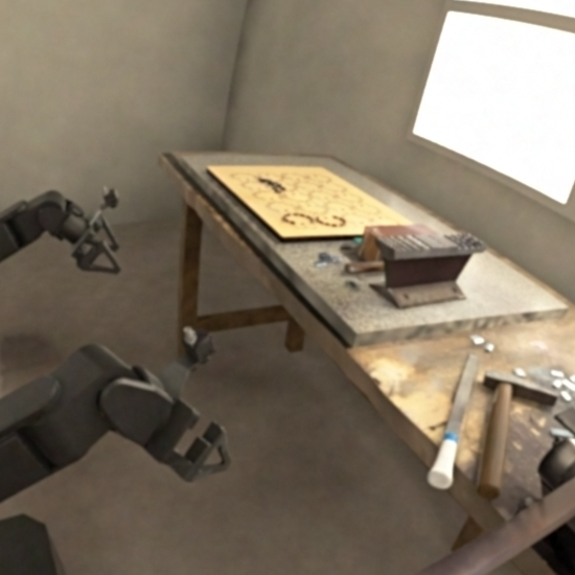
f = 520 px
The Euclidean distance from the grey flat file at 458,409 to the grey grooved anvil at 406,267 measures 319 millimetres.
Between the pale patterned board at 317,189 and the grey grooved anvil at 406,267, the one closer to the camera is the grey grooved anvil.
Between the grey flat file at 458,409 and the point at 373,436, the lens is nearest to the grey flat file at 458,409.
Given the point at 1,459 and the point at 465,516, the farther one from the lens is the point at 465,516.
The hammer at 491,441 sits 625 millimetres from the camera.
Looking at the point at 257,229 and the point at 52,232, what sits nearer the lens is the point at 52,232.
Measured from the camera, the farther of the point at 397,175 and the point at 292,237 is the point at 397,175.
